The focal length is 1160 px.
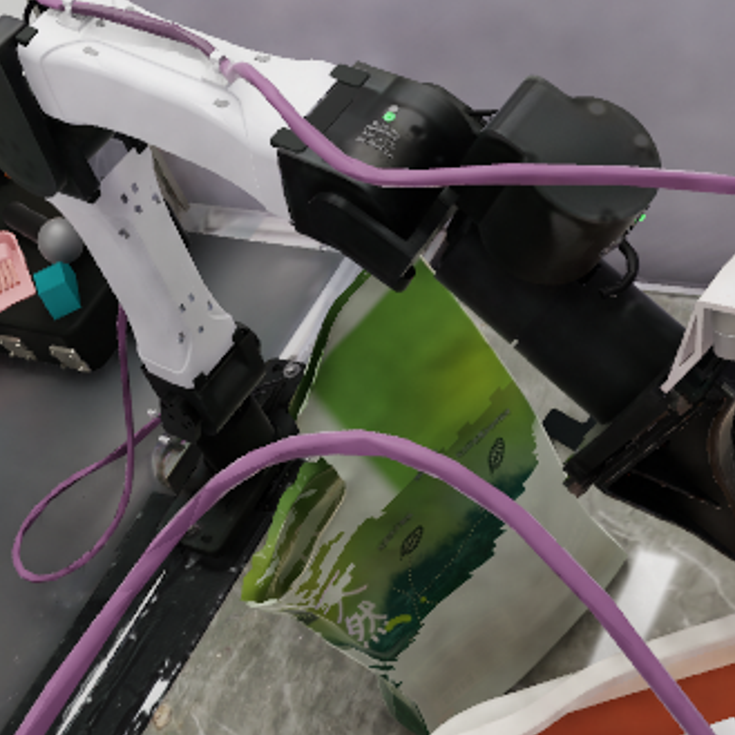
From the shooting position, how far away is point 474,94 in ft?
3.204

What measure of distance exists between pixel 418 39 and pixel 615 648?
495 millimetres

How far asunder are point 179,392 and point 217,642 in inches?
7.83

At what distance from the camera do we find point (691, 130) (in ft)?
2.974

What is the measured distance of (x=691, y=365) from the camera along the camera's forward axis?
1.579 ft

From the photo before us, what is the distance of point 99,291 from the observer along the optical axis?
1138mm

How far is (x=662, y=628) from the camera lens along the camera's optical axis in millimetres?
785

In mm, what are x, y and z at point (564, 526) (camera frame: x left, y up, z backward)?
(-122, -101, -748)

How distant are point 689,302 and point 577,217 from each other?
1.760 feet

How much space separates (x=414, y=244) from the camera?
20.90 inches

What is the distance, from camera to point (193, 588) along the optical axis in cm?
93.2

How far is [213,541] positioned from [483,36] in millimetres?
447

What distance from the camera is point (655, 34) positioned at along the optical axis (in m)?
0.851

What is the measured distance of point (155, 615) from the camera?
92.6 centimetres

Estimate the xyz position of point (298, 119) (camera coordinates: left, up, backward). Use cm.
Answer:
(2.9, 9.7, -46.6)

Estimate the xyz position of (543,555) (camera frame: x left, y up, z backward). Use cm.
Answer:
(-4.9, -5.3, -33.1)

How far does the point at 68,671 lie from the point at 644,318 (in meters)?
0.297
